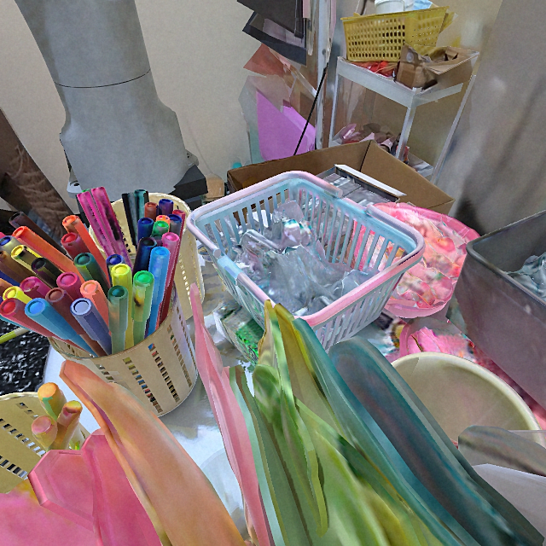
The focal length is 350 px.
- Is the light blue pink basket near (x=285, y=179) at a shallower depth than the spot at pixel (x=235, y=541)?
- Nope.
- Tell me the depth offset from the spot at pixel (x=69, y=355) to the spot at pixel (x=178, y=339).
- 1.6 in.
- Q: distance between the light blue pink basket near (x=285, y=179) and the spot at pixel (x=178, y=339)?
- 7.1 in.
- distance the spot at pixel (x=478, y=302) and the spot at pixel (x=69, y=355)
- 10.9 in.
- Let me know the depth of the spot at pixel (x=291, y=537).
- 2.7 in.
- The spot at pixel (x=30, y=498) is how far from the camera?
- 4.2 in.
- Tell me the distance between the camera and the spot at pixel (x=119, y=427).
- 3.9 in.
